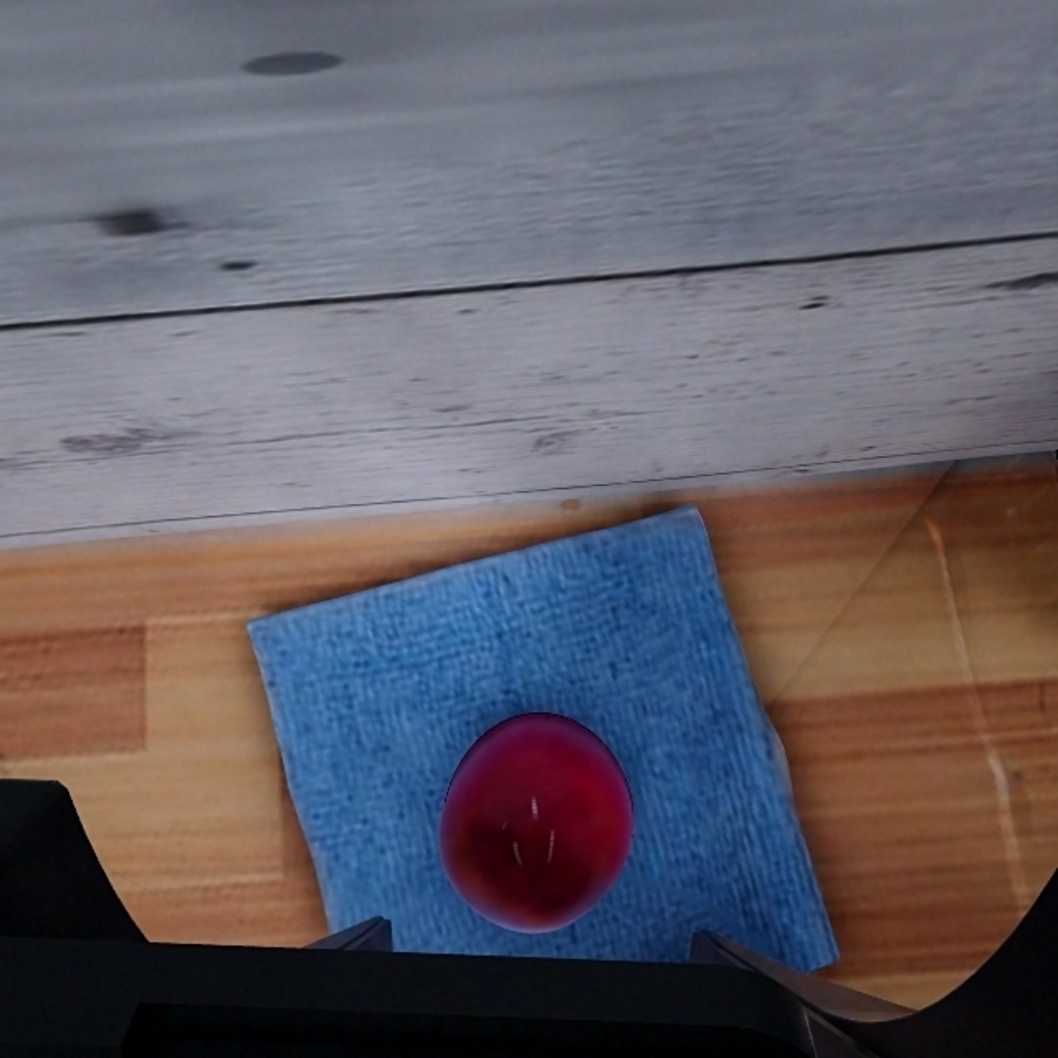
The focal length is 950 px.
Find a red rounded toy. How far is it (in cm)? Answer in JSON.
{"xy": [544, 799], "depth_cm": 16.2}
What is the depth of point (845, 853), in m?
0.21
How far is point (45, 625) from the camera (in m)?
0.22
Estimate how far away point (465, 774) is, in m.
0.18
